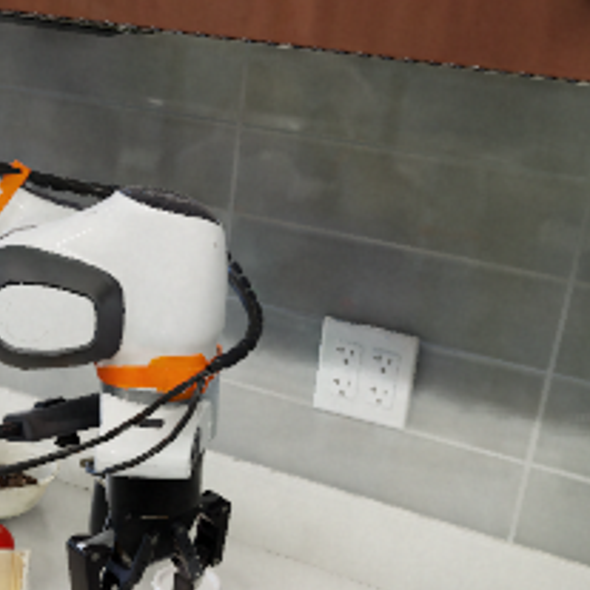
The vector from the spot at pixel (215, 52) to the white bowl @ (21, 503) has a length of 596 millimeters.
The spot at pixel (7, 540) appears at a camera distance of 1008 millimeters.
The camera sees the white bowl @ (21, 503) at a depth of 1121 millimeters.
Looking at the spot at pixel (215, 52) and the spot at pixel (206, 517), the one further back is the spot at pixel (215, 52).
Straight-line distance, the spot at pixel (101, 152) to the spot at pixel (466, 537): 644 millimeters.
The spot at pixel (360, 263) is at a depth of 1032 millimeters.
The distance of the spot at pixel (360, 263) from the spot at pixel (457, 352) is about 147 millimeters.
